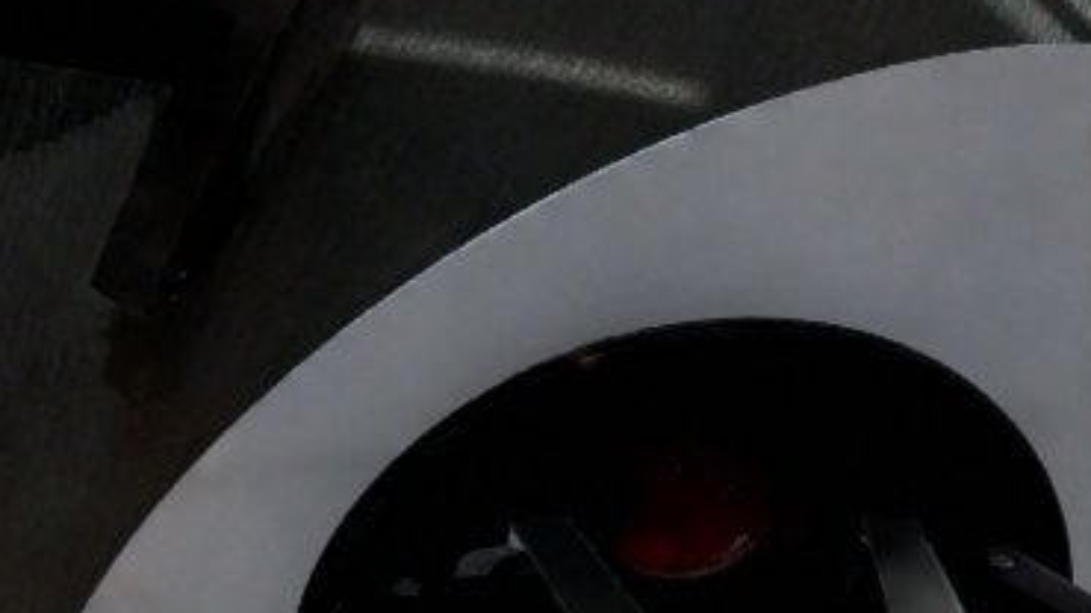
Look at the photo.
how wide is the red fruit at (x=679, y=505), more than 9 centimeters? nope
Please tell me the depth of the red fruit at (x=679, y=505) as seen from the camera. 157 millimeters
